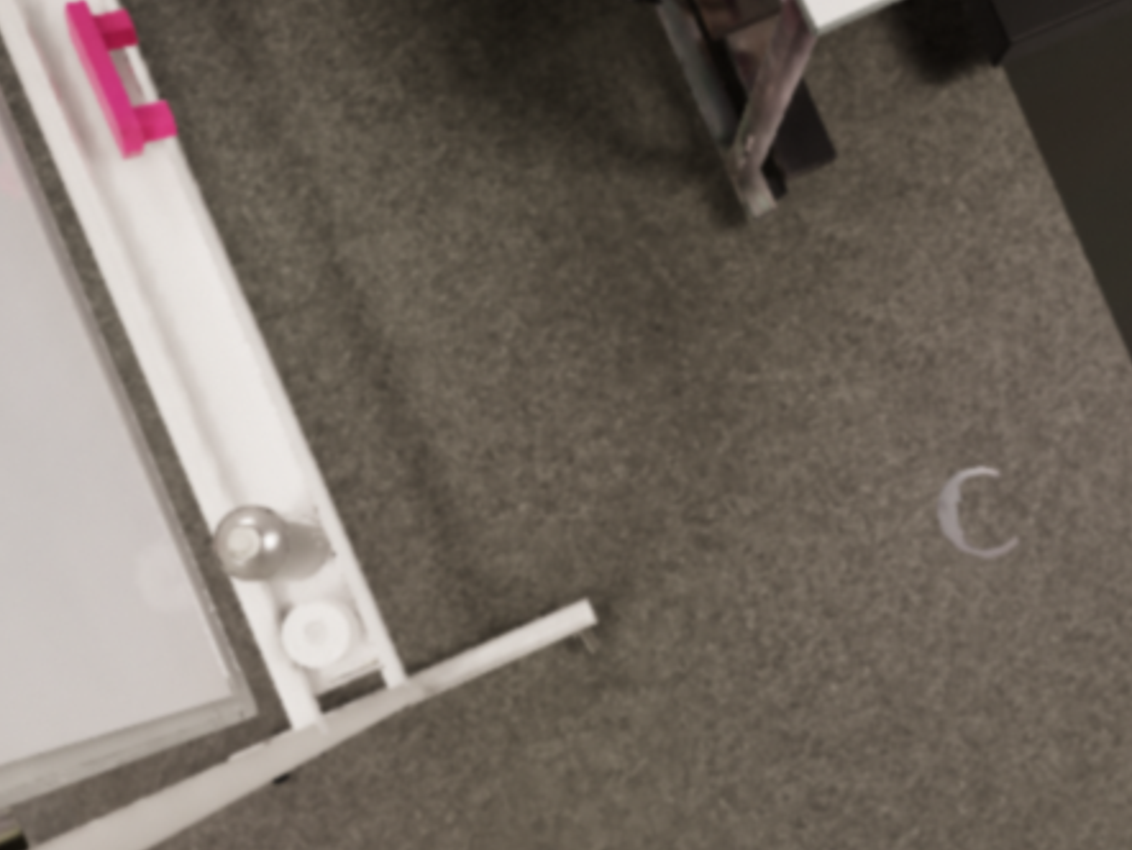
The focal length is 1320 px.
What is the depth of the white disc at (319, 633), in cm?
119.8
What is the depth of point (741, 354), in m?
1.974
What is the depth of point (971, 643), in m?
1.976
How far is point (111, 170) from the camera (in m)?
1.284
